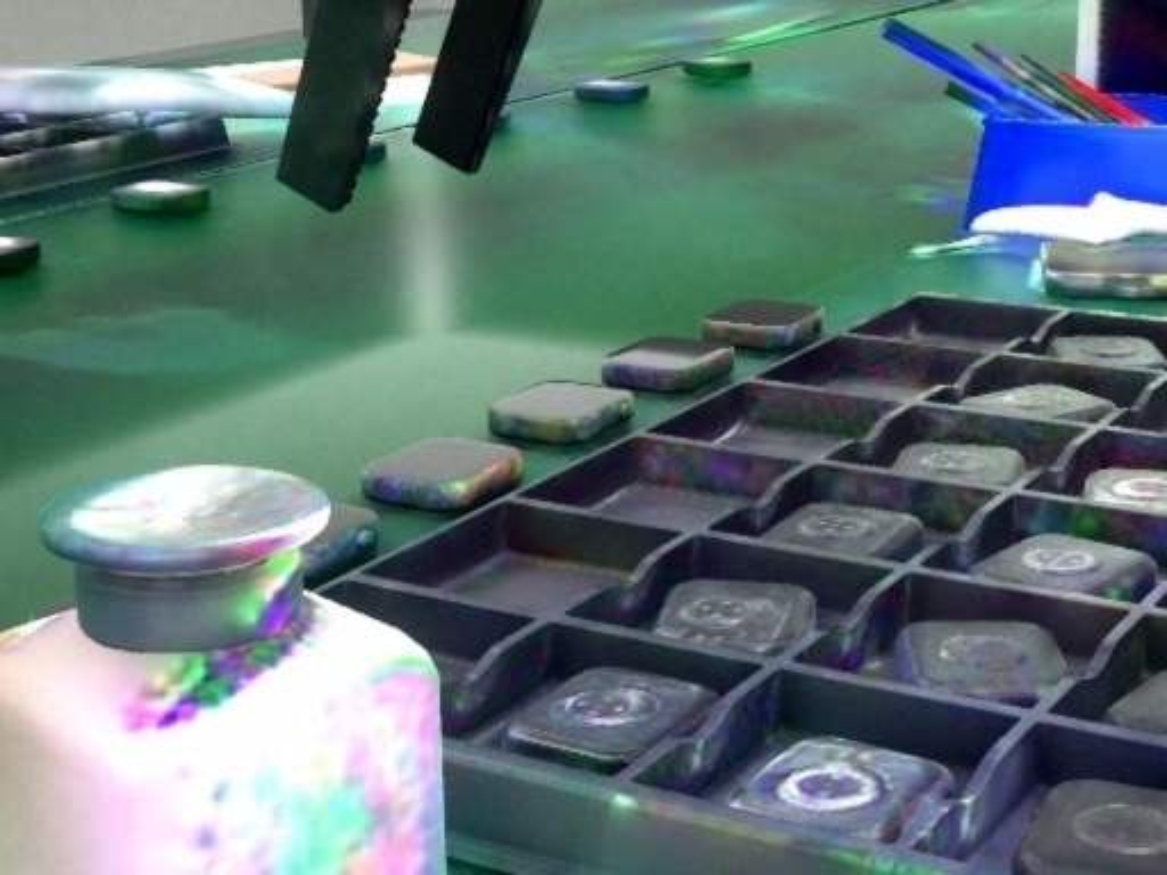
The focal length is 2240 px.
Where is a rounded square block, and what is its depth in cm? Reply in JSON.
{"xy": [643, 372], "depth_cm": 82.5}
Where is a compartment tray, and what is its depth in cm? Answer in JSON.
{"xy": [137, 142], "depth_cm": 135.4}
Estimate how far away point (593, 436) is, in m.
0.767
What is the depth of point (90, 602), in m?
0.361
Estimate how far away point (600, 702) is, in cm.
51.8
